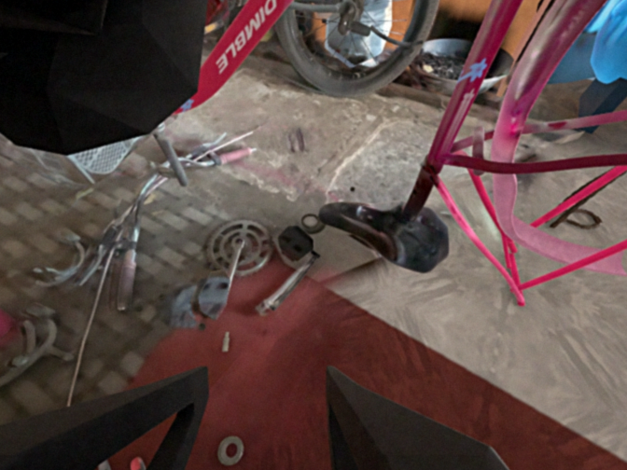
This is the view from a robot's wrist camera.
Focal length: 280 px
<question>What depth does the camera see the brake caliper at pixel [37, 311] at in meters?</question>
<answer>0.485m</answer>
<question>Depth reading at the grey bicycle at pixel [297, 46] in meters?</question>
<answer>0.938m</answer>
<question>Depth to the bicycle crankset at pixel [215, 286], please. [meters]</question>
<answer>0.486m</answer>
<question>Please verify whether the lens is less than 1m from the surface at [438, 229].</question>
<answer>yes</answer>
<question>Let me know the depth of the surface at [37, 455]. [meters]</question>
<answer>0.043m</answer>
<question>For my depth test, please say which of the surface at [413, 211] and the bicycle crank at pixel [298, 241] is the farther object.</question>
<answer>the bicycle crank at pixel [298, 241]</answer>
